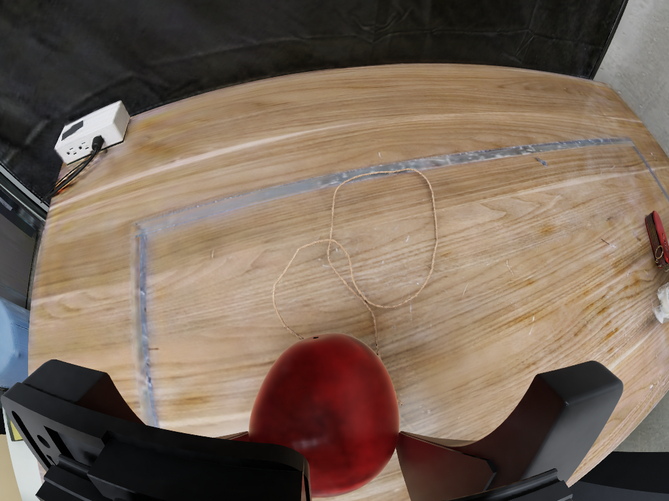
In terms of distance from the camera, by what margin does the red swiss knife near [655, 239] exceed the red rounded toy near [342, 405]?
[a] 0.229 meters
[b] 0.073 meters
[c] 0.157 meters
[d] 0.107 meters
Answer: a
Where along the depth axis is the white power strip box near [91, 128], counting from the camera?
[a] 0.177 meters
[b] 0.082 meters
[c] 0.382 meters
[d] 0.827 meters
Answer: c
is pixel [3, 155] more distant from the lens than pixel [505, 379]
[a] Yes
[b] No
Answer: a
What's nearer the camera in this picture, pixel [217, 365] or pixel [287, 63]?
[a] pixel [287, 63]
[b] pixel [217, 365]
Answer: b
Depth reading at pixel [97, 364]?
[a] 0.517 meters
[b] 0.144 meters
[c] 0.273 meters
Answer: c
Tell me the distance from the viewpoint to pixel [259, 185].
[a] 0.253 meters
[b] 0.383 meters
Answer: b
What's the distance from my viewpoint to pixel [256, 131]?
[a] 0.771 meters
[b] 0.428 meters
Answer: b
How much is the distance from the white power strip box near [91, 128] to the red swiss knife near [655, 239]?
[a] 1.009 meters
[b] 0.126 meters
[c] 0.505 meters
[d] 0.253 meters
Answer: a
